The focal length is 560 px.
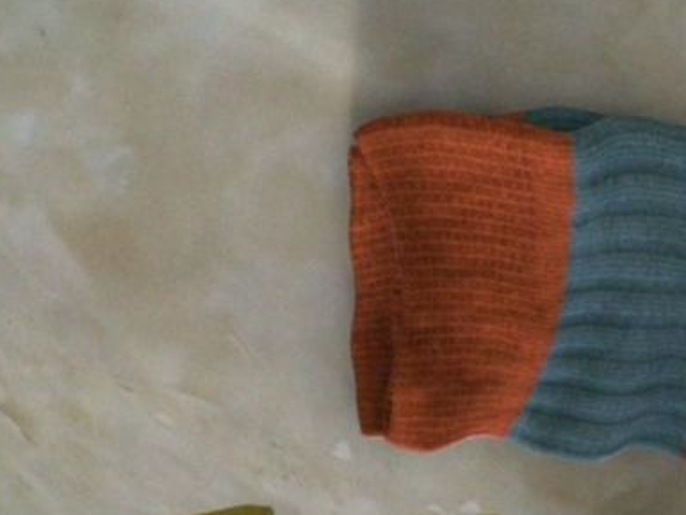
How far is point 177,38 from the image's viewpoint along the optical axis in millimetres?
125

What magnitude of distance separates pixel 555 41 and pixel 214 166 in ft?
0.287

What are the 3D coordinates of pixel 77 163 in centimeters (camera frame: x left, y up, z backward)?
(7.1, 2.5, -13.7)

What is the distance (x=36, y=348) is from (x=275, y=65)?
0.113 meters

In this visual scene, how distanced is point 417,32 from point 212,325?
0.092 meters

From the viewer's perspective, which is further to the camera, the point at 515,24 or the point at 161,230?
the point at 161,230

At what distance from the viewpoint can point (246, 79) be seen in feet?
0.418

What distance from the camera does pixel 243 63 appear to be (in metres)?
0.126

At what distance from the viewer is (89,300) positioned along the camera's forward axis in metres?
0.150

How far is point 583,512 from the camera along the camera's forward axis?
0.540 ft

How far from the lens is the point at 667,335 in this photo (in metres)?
0.128

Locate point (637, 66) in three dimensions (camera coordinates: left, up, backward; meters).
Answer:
(-0.071, 0.047, -0.119)

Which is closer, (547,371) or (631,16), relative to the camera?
(631,16)

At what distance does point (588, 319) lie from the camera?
13.2cm

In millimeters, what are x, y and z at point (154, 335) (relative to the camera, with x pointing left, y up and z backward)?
(54, -22, -152)

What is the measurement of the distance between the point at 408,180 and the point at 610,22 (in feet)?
0.209

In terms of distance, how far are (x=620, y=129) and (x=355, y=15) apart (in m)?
0.066

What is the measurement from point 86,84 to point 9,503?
0.549 ft

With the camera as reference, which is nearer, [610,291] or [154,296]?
[610,291]

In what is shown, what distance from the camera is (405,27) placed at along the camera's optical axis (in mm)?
121

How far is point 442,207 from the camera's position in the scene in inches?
4.77
